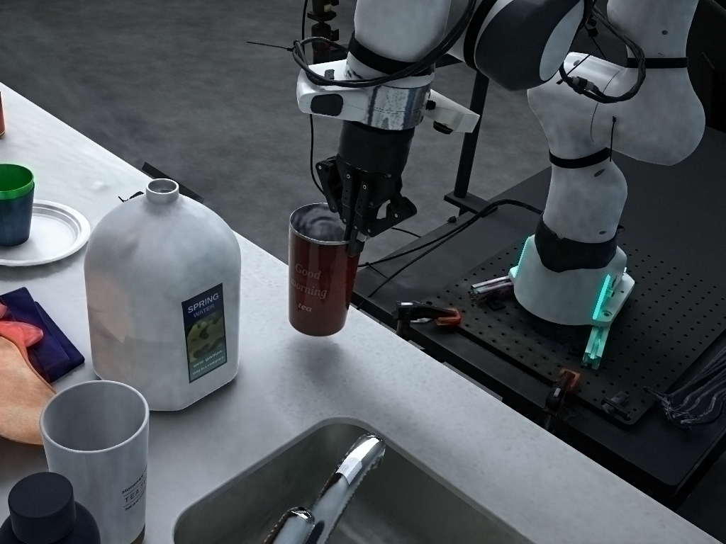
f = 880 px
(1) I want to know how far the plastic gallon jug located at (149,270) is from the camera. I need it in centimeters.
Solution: 88.7 cm
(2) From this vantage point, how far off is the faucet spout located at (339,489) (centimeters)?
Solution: 74.6 cm
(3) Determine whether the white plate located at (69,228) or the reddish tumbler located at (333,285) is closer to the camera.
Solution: the reddish tumbler
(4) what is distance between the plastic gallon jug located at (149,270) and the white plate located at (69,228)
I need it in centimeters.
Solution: 44.5 cm
